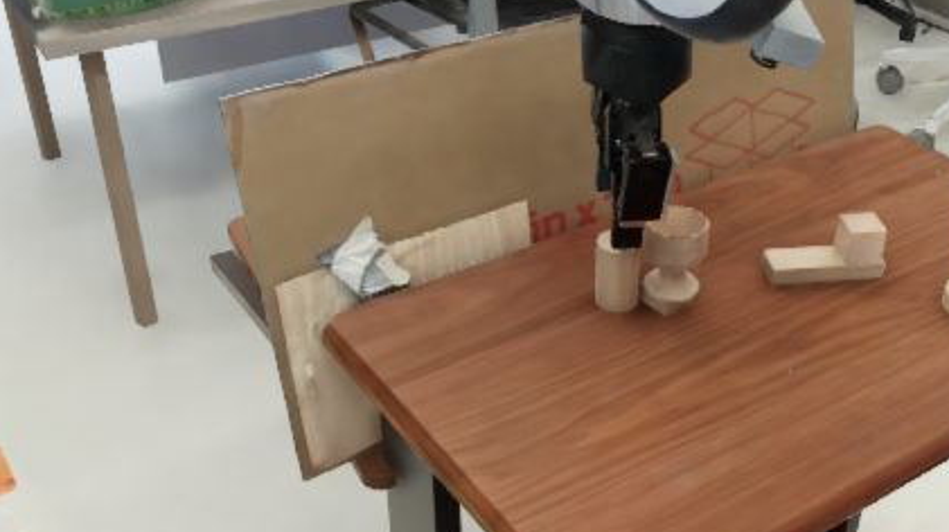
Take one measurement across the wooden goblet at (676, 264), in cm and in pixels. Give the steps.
Actual size ≈ 7.1 cm
Opposite edges: (676, 205), (676, 302)
Apparent size = 302 − 205 = 97 px
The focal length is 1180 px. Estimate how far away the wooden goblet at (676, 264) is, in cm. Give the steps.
Depth = focal length × actual size ÷ apparent size = 1180 × 7.1 ÷ 97 = 86.4 cm
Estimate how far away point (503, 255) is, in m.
0.931
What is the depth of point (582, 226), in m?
0.990
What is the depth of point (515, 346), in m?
0.834
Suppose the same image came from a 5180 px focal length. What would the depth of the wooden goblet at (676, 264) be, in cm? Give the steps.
Depth = focal length × actual size ÷ apparent size = 5180 × 7.1 ÷ 97 = 379.2 cm
